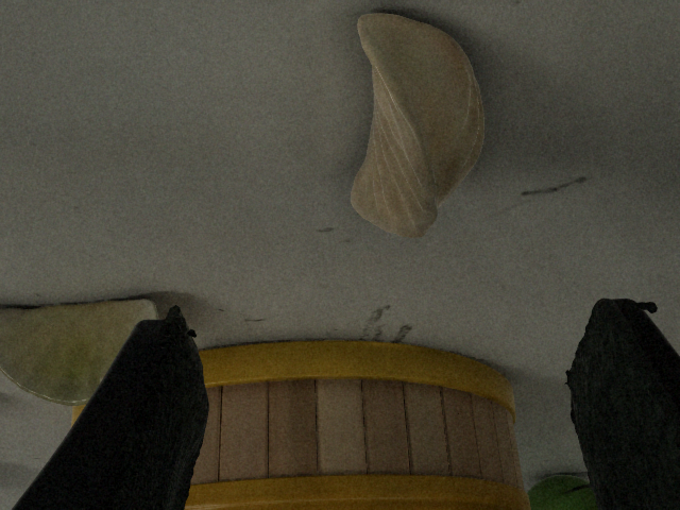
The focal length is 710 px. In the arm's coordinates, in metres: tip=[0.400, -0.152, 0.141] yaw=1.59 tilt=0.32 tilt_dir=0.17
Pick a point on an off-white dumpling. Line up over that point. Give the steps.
Off-white dumpling: pixel (409, 169)
Going straight down, the gripper lands at: (362, 30)
Offset right in the image ~ 0.008 m
Offset up in the image ~ -0.011 m
Image right, in the arm's axes = (cos(yaw), sin(yaw)) = (cos(1.59), sin(1.59)) = (-0.019, 1.000)
Image up, in the arm's axes = (-sin(yaw), cos(yaw)) = (-1.000, -0.019)
Move = offset right * image right + offset up * image up = 0.008 * (-0.019, 1.000) + (-0.011) * (-1.000, -0.019) = (0.011, 0.008) m
New position = tip + move = (0.400, -0.152) + (0.011, 0.008) = (0.411, -0.144) m
Distance to move = sqrt(0.011**2 + 0.008**2) = 0.014 m
Lined up to begin with (within 0.02 m)? 0.014 < 0.02, so yes
